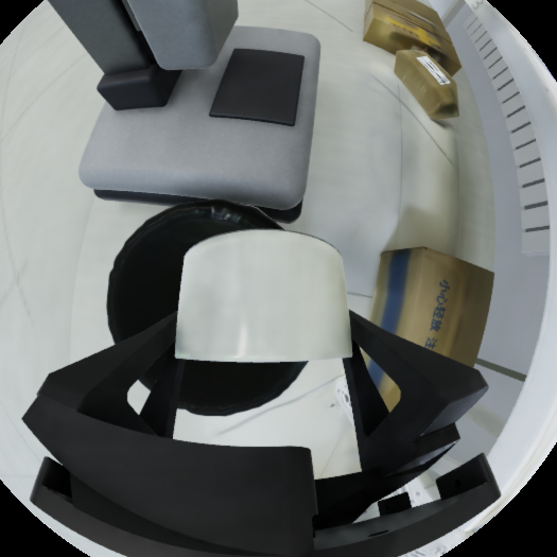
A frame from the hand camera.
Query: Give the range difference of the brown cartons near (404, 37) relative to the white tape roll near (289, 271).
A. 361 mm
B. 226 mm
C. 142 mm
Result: A.
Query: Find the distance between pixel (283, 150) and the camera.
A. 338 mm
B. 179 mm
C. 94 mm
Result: A.
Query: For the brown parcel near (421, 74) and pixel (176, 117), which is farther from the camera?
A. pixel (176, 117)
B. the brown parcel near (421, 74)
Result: B.
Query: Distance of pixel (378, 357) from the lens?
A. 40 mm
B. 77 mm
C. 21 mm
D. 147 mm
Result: B.
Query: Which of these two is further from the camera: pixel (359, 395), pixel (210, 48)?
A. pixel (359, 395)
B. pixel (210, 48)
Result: B.
